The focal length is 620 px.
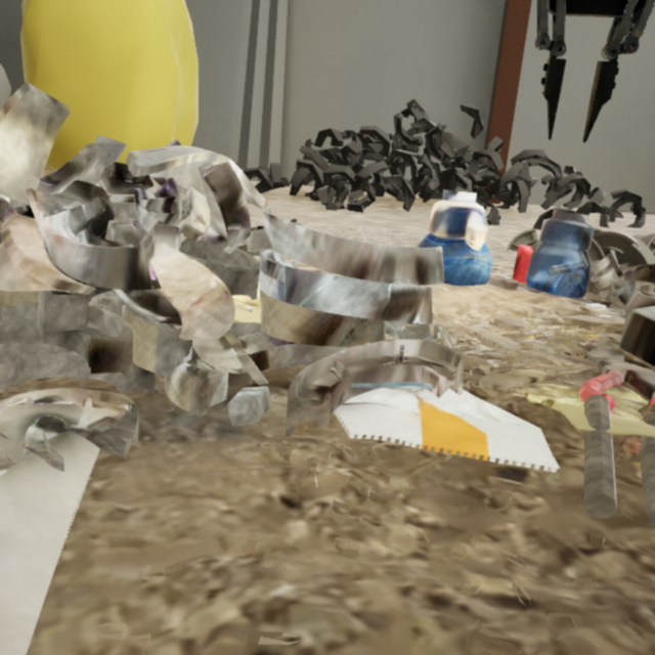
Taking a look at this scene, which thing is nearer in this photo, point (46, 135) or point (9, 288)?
point (9, 288)

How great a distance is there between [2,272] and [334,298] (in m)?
0.203

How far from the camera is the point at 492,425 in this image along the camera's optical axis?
1.226 ft

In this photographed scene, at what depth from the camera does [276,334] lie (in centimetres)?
45.9

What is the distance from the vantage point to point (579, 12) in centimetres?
45.6

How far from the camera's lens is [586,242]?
0.785 m

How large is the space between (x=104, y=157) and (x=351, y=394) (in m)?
0.265

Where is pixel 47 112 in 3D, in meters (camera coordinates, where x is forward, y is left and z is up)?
(0.407, 0.183, 0.141)

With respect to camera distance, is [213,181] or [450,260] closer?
[213,181]

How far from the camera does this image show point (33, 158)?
0.405 meters

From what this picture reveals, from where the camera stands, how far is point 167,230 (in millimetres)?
390

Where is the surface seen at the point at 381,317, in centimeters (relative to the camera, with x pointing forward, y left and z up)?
(42.6, -3.7, 0.7)

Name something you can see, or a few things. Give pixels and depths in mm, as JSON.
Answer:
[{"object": "grey curved metal band", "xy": [90, 210], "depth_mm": 402}, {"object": "blue container", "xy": [464, 237], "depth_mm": 776}]

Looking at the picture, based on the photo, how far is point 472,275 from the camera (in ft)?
2.544

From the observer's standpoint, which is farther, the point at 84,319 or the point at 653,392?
the point at 653,392

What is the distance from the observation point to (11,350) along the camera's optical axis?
0.411 metres

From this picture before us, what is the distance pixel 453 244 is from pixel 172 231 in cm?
46.2

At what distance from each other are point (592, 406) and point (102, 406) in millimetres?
279
